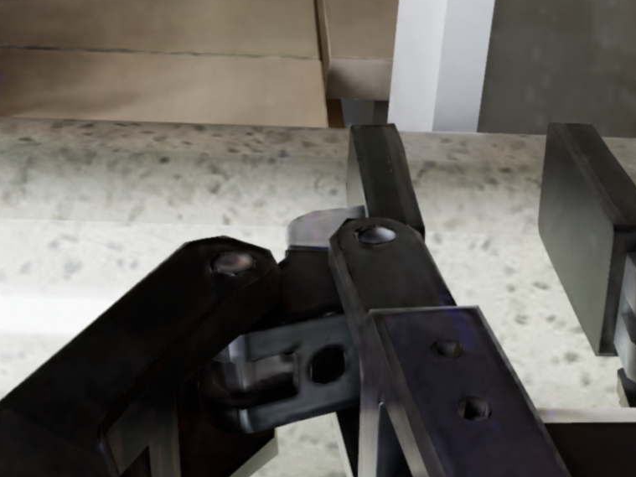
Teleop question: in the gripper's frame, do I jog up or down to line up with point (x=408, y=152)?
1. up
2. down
2.
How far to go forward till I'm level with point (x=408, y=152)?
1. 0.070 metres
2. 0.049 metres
2.
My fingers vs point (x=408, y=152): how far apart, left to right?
0.003 metres to the left
